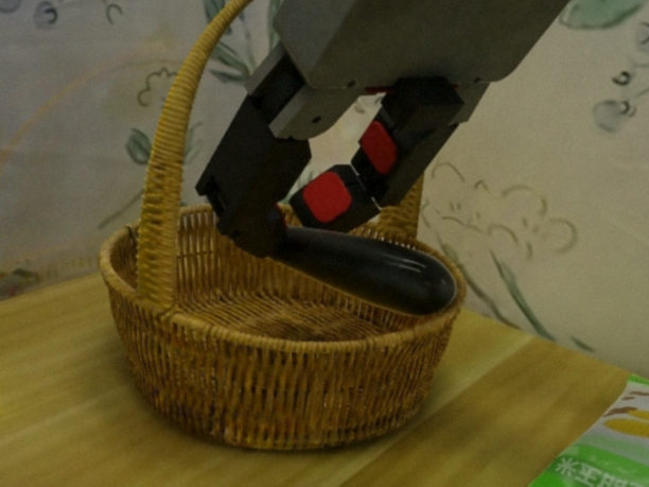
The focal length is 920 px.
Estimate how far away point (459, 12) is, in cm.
51.5
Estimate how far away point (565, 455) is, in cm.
58.0
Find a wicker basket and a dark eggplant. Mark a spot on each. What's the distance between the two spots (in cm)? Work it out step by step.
Wicker basket: pixel (370, 389), depth ~ 58.1 cm
Dark eggplant: pixel (332, 253), depth ~ 61.7 cm
Difference across the image ~ 8.8 cm
Depth difference = 61.7 - 58.1 = 3.6 cm
Total distance = sqrt(difference across the image**2 + depth difference**2) = sqrt(8.8**2 + 3.6**2) = 9.5 cm
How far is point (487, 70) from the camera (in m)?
0.590
